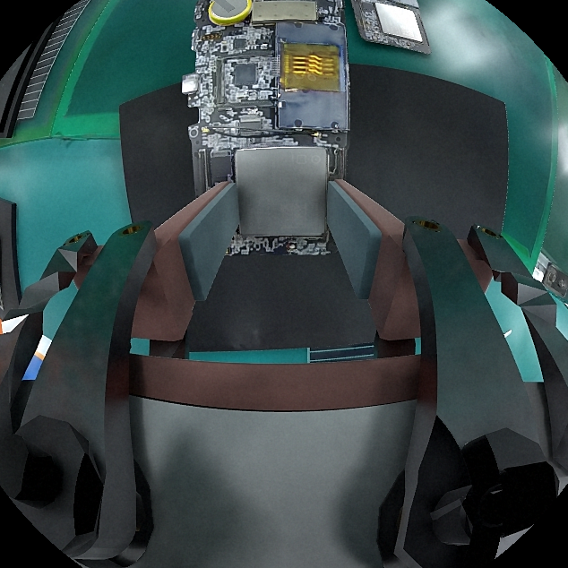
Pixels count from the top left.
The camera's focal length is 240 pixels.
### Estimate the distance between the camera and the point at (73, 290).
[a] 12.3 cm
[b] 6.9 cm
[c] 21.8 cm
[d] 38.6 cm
[c]

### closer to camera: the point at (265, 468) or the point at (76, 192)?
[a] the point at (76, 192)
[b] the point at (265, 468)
[b]

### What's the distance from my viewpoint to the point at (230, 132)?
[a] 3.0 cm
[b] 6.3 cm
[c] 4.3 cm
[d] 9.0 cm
[d]

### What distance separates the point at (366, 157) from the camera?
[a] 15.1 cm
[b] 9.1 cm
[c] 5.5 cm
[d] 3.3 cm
[a]

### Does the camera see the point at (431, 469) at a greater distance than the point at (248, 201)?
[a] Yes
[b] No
[b]

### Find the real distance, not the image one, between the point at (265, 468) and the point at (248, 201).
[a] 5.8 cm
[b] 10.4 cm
[b]

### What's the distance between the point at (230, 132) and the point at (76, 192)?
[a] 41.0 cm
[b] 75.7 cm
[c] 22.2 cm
[c]

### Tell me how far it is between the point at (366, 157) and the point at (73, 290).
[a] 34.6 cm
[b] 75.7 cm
[a]

